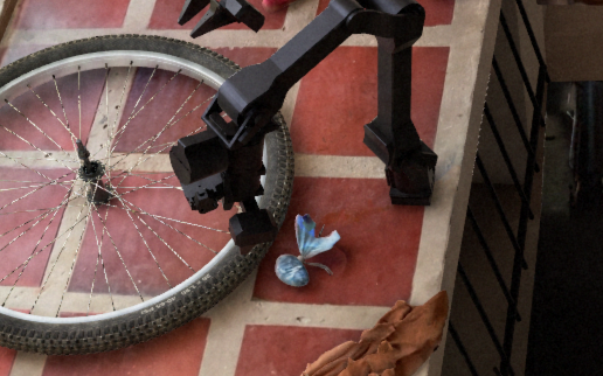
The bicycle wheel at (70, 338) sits 7.7 ft from the camera.
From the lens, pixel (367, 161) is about 8.3 ft away.
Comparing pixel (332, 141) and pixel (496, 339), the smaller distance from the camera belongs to pixel (332, 141).
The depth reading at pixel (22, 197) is 8.5 ft.
